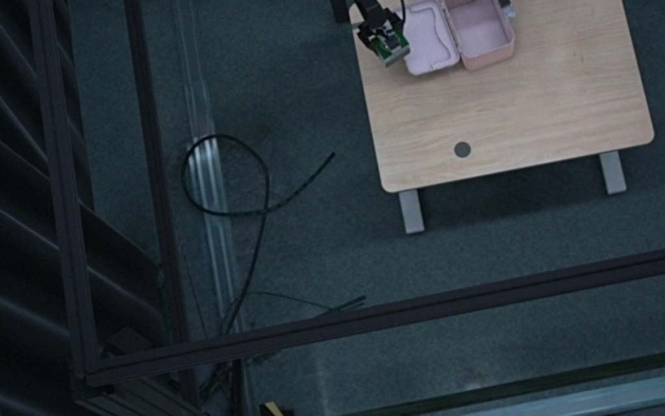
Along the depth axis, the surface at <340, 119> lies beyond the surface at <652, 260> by eight feet.
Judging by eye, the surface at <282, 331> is nine feet from the camera.
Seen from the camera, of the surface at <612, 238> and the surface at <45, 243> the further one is the surface at <612, 238>.
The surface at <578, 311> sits sixteen feet from the camera.
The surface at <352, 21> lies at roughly fifteen feet from the camera.
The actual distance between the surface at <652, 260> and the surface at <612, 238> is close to seven feet.
